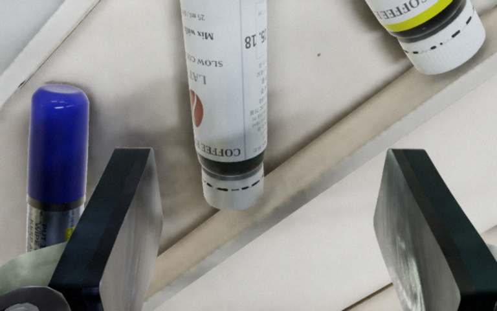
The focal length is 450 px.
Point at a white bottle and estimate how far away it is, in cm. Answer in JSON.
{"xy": [241, 32], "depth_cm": 11.9}
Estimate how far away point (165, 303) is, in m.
0.21
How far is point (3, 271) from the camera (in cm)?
6.7
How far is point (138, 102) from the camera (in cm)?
15.5
